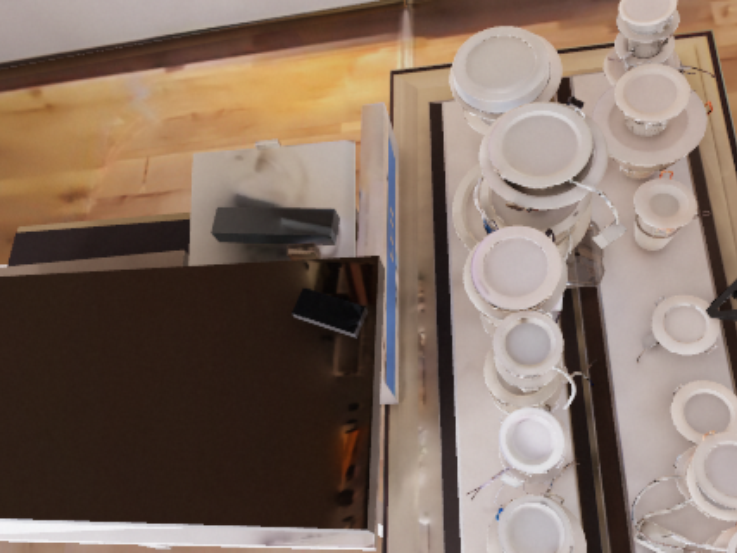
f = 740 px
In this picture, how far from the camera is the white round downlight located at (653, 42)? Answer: 47.2 inches
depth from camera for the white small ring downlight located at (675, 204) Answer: 45.5 inches
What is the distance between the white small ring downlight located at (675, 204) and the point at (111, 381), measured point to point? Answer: 35.0 inches
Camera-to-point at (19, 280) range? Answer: 46.3 inches
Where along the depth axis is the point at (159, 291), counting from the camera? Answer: 43.8 inches
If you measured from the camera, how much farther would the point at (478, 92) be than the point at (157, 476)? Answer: 6.8 inches
